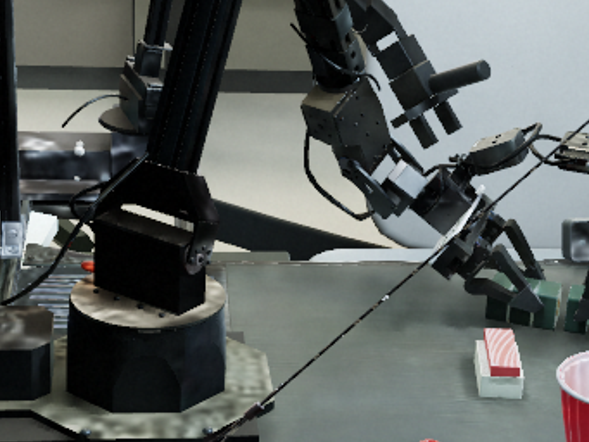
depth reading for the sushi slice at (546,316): 1.37 m
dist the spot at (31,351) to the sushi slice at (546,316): 0.51 m
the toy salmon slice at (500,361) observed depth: 1.24 m
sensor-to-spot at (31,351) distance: 1.13 m
